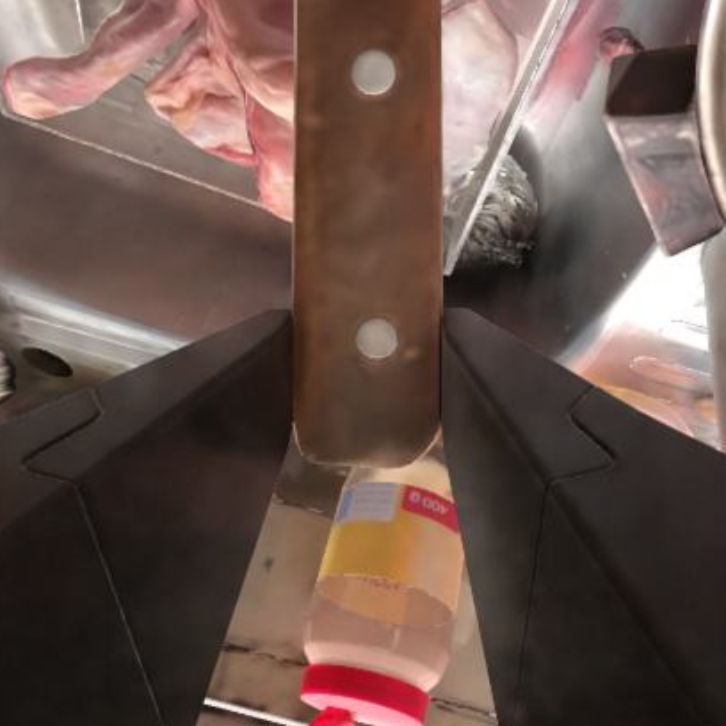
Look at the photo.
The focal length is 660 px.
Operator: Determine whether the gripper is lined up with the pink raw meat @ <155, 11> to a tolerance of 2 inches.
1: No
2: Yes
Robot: 1
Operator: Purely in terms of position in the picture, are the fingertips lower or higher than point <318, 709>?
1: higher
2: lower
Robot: 1
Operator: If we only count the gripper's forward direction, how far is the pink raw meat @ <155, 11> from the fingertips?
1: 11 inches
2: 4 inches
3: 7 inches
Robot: 1
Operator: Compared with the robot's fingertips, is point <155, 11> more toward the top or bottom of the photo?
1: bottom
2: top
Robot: 2
